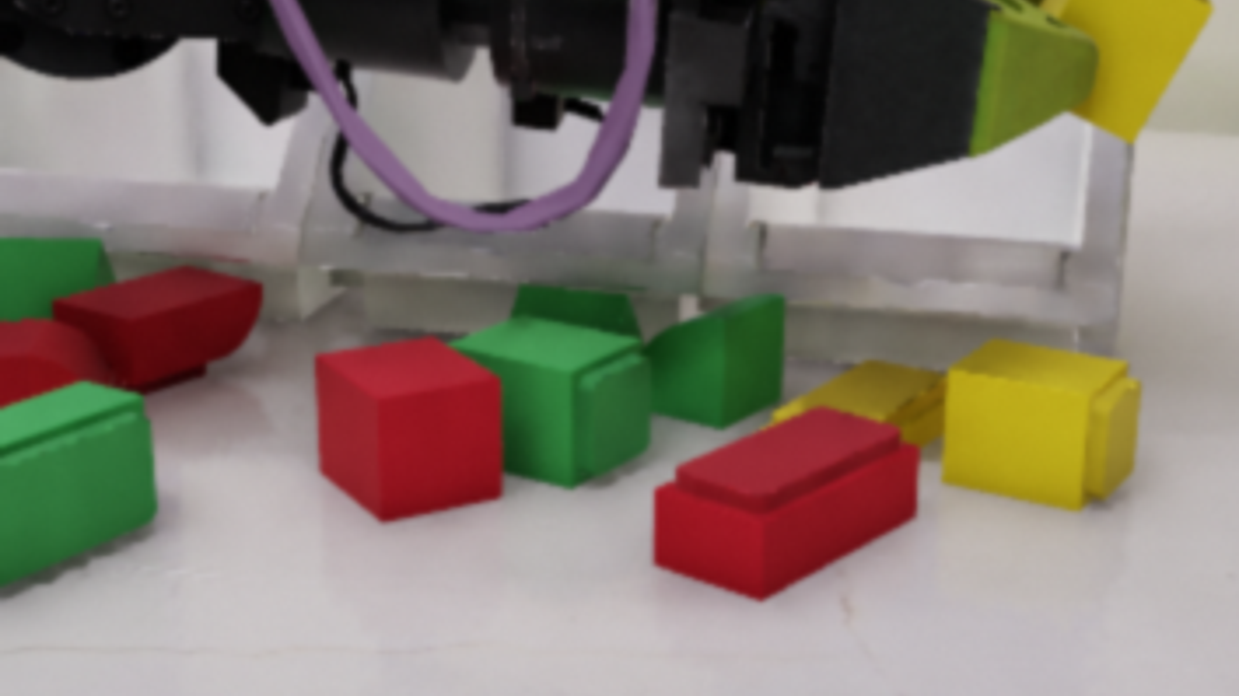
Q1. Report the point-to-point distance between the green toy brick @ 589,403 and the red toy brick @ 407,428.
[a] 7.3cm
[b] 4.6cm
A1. b

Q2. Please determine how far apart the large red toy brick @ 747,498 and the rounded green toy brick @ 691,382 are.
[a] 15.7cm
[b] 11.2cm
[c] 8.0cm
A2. b

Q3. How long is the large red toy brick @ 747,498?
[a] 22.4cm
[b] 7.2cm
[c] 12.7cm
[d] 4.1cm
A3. b

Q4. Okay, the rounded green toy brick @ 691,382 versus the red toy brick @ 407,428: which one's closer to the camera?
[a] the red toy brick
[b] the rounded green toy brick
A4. a

